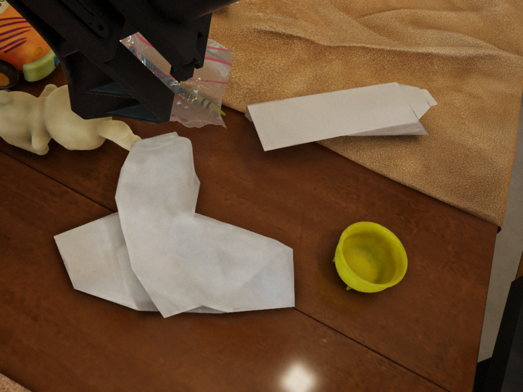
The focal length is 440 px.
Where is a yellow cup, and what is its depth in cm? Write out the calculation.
Position in the image: (384, 264)
Edge pixels: (354, 223), (384, 289)
Size in pixels = sqrt((384 - 354)**2 + (289 - 223)**2) = 72 px
True size ~ 6.0 cm
Depth = focal length * true size / size in pixels = 440 * 6.0 / 72 = 36.7 cm
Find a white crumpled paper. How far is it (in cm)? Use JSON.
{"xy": [180, 251], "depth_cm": 35.4}
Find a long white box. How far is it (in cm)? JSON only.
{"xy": [353, 112], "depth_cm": 44.0}
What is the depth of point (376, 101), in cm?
45.2
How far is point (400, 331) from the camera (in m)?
0.370
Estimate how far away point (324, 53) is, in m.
0.535
